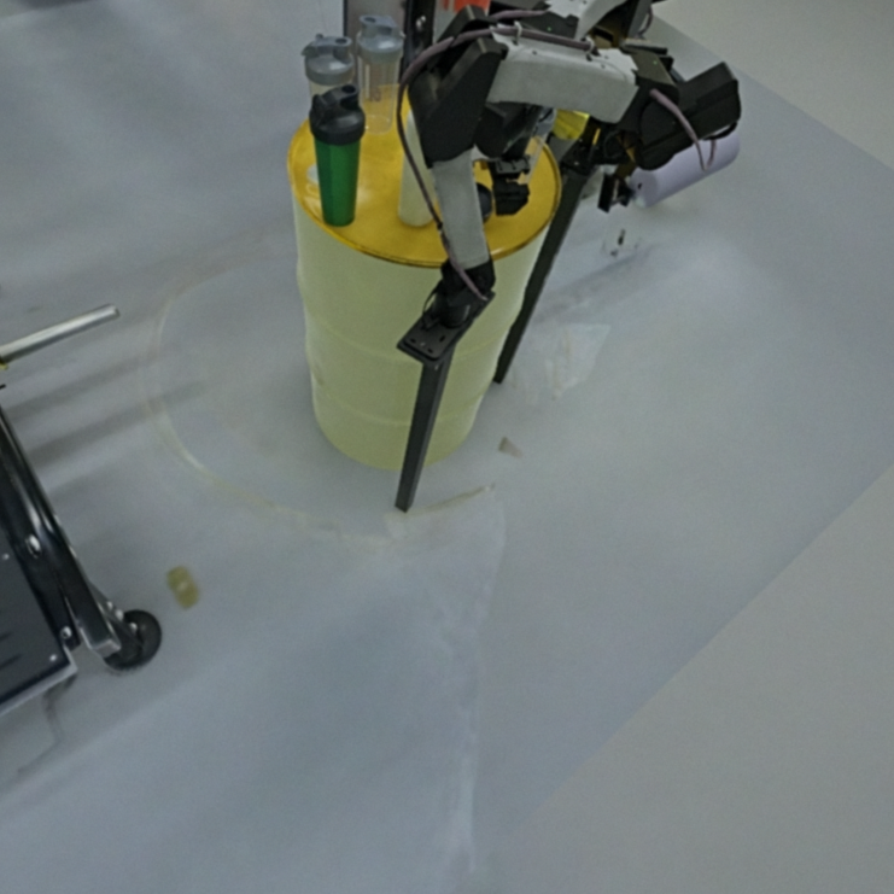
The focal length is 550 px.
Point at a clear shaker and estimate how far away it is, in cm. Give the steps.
Pixel: (383, 89)
Edge pixels: (370, 133), (378, 64)
Apparent size = √((378 - 370)² + (133 - 64)²) = 69 px
Actual size ≈ 14.0 cm
Distance = focal length · actual size / apparent size = 550 · 14.0 / 69 = 111.6 cm
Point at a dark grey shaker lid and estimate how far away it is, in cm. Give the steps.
Pixel: (344, 107)
Edge pixels: (308, 114), (365, 114)
Apparent size = 365 - 308 = 57 px
Actual size ≈ 9.3 cm
Distance = focal length · actual size / apparent size = 550 · 9.3 / 57 = 89.7 cm
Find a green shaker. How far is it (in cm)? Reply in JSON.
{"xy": [329, 163], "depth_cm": 94.9}
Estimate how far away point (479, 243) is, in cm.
80.3
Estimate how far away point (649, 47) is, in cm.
74.6
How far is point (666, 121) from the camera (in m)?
0.66
